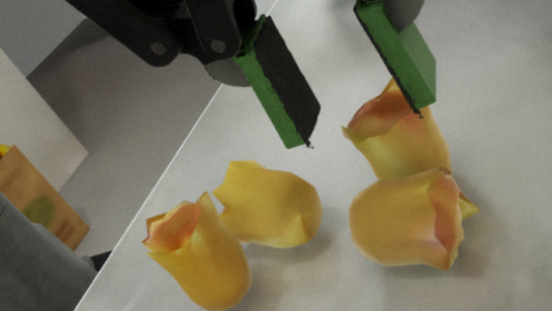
Prompt: Looking at the dumpling at (414, 229), how wide is it? Round it.
Response: 4cm

Prompt: Looking at this photo, what's the depth of the dumpling at (414, 229)? Round it.
Response: 23cm

